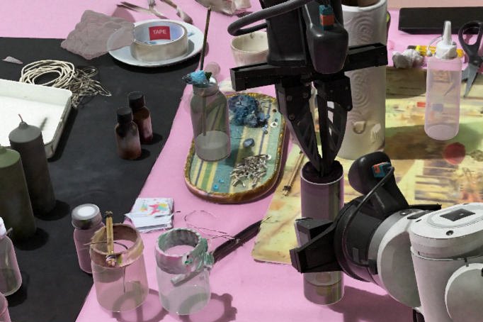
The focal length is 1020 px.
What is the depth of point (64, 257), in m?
1.129
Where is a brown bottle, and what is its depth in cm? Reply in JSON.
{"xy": [128, 143], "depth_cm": 127.3}
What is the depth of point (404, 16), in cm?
157.5
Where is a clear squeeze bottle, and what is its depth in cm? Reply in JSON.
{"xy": [448, 74], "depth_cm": 123.9}
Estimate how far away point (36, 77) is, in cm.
148.2
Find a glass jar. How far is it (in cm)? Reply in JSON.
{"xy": [127, 286], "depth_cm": 103.2}
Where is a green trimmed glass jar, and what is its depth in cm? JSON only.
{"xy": [179, 283], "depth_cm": 101.5}
